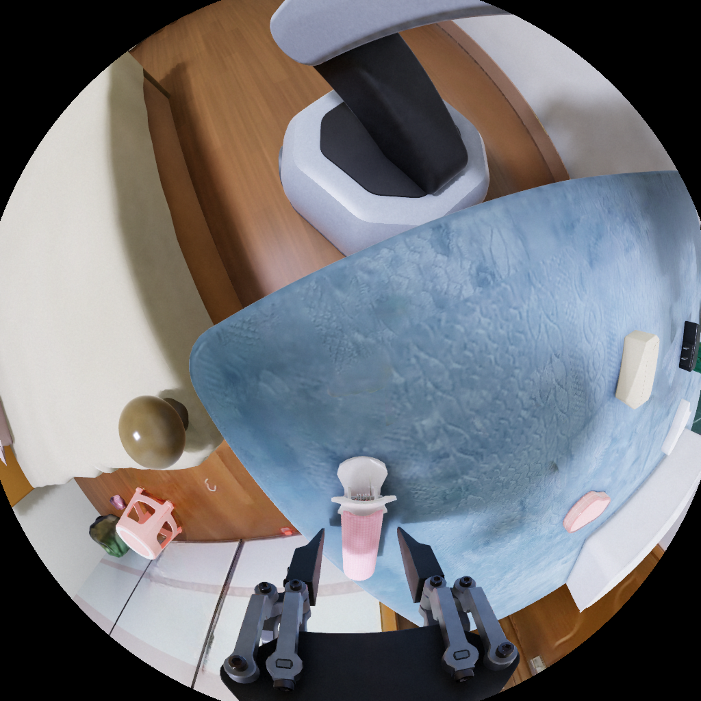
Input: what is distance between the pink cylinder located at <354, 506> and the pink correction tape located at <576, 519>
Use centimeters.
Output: 24.6 centimeters.
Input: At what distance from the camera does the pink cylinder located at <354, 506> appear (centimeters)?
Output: 10.8 centimeters.
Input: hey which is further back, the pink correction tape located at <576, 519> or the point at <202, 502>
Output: The point at <202, 502>.
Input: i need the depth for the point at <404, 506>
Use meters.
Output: 0.144 meters.
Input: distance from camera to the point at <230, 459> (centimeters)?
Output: 93.2 centimeters.
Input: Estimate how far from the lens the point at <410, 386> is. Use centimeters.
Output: 12.5 centimeters.
